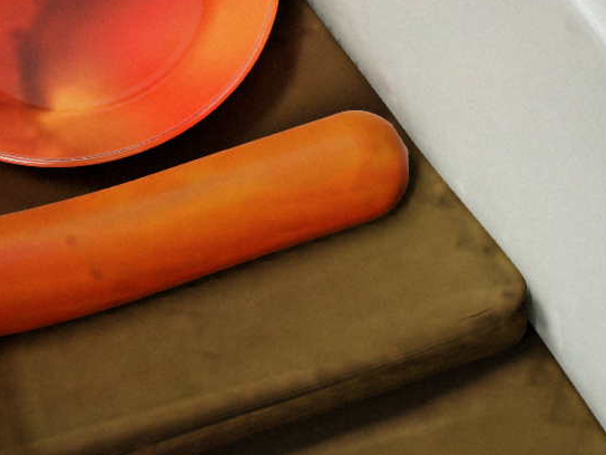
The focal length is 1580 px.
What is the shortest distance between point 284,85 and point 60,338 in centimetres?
8.0

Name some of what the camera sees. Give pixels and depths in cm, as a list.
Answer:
- orange sausage (178, 213): 33.8 cm

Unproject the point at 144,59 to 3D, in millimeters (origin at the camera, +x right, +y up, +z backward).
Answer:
(-37, 39, -370)

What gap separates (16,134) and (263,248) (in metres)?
0.061

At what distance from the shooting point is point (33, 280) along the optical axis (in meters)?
0.336

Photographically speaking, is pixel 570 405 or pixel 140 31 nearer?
pixel 570 405

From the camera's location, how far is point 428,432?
13.20 inches

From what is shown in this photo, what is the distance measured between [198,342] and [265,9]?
0.260ft

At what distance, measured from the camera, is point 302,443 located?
337mm

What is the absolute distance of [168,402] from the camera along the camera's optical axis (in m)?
0.334

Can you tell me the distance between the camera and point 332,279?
1.131ft

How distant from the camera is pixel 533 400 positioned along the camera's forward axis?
0.336m

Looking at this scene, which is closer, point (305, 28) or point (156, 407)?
point (156, 407)

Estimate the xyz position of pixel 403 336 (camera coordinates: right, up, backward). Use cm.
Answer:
(2.1, -2.3, -33.4)

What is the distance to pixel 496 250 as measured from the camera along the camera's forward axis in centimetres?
33.6

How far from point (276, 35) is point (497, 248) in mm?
80

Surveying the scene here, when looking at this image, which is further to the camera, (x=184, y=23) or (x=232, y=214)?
(x=184, y=23)

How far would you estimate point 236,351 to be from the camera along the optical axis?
1.110 feet
